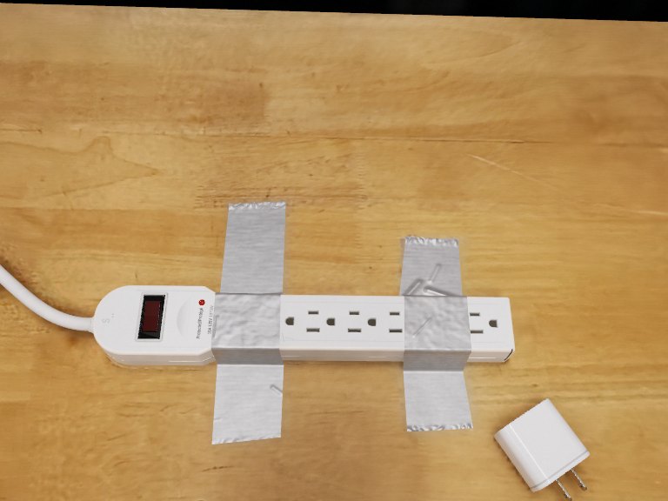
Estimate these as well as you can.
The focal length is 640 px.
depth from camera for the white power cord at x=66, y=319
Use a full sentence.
The distance from the camera to the white power cord at x=66, y=319 comes out to 0.440m.
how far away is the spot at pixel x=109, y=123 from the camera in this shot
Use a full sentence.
Along the camera's viewing axis, the spot at pixel x=109, y=123 is 0.544m out.
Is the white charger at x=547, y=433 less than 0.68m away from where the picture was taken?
yes
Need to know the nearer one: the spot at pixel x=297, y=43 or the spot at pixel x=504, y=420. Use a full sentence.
Depth-wise, of the spot at pixel x=297, y=43 and the spot at pixel x=504, y=420, the nearer is the spot at pixel x=504, y=420.
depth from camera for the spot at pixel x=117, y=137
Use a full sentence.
The distance between the lens and the spot at pixel x=117, y=137 is 0.537m.
